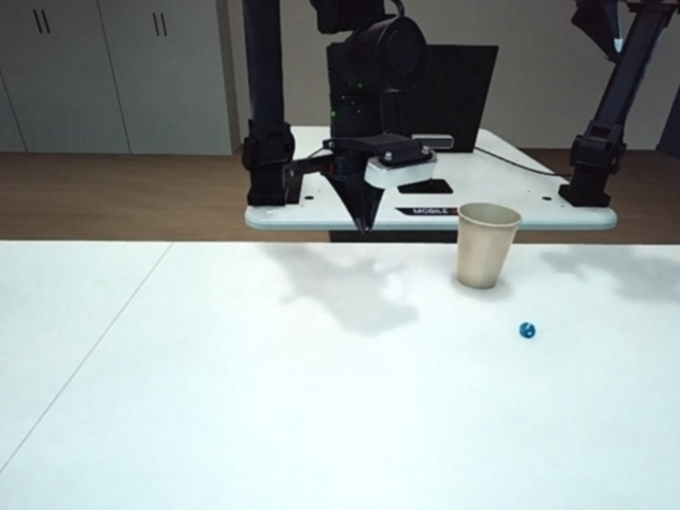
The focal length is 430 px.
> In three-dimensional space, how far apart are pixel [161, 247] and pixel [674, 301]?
about 68.5 cm
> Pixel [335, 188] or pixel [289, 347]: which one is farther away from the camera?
pixel [335, 188]
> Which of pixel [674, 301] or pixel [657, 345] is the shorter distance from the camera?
pixel [657, 345]
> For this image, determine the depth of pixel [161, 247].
about 63.5 cm
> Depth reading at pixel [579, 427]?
about 35.2 cm
